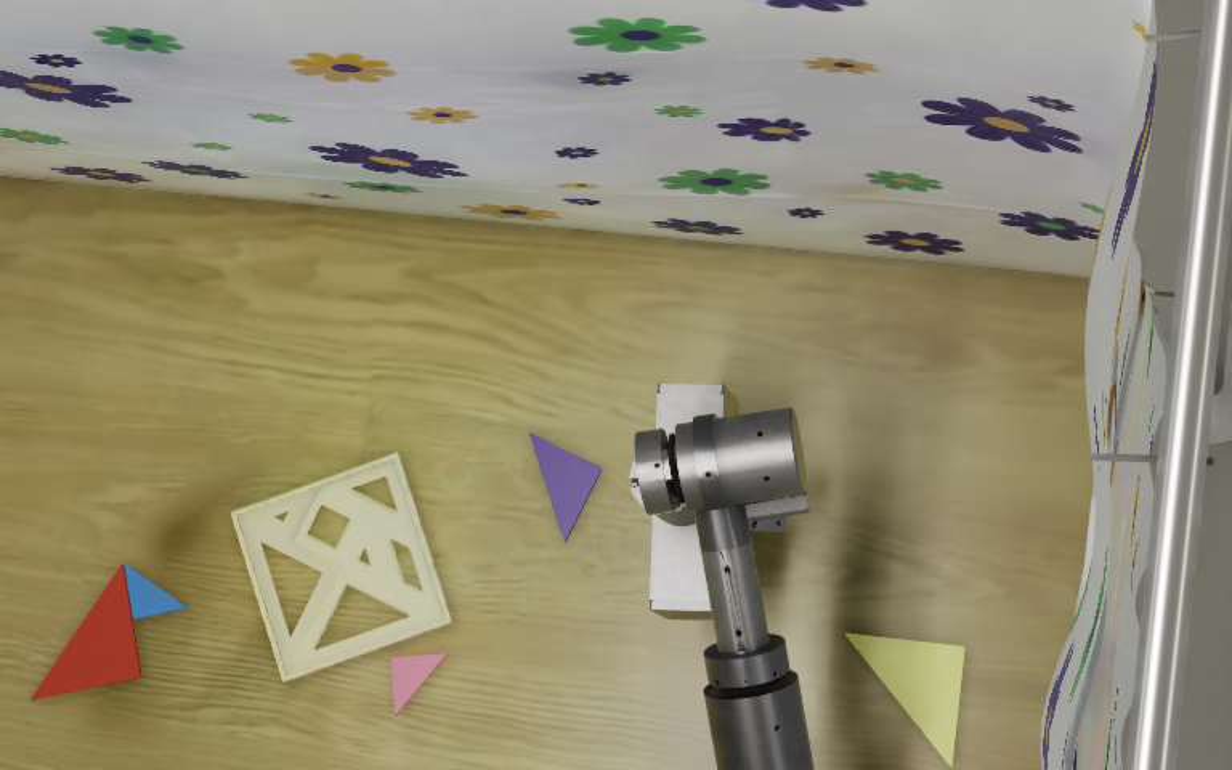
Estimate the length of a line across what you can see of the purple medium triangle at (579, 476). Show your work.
True span ≈ 4.0 cm
Edges: (547, 487), (601, 470)
Span in the image = sqrt((601 - 547)^2 + (487 - 470)^2) = 57 px
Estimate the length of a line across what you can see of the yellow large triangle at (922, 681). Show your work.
True span ≈ 5.9 cm
Edges: (898, 701), (965, 648)
Span in the image = sqrt((965 - 898)^2 + (701 - 648)^2) = 85 px
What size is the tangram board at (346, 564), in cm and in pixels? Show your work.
True span ≈ 13.0 cm
Edges: (256, 595), (426, 538)
Span in the image = sqrt((426 - 256)^2 + (595 - 538)^2) = 179 px
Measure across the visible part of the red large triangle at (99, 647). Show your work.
True span ≈ 5.7 cm
Edges: (77, 632), (140, 675)
Span in the image = sqrt((140 - 77)^2 + (675 - 632)^2) = 76 px
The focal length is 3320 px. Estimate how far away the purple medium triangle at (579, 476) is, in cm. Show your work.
Distance from the camera = focal length * true span / span in the image = 3320 * 4.0 / 57 = 233.0 cm
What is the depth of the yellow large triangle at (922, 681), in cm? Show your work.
Distance from the camera = focal length * true span / span in the image = 3320 * 5.9 / 85 = 230.4 cm
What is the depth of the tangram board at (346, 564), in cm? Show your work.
Distance from the camera = focal length * true span / span in the image = 3320 * 13.0 / 179 = 241.1 cm
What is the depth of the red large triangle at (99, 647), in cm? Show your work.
Distance from the camera = focal length * true span / span in the image = 3320 * 5.7 / 76 = 249.0 cm
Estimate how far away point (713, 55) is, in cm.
181.9
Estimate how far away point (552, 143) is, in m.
2.029
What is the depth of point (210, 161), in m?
2.207
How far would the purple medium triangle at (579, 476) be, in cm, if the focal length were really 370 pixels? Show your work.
Distance from the camera = focal length * true span / span in the image = 370 * 4.0 / 57 = 26.0 cm
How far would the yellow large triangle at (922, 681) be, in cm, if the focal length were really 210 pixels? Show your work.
Distance from the camera = focal length * true span / span in the image = 210 * 5.9 / 85 = 14.6 cm
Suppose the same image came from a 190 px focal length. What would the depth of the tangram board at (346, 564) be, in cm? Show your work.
Distance from the camera = focal length * true span / span in the image = 190 * 13.0 / 179 = 13.8 cm
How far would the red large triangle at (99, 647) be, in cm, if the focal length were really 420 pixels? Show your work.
Distance from the camera = focal length * true span / span in the image = 420 * 5.7 / 76 = 31.5 cm
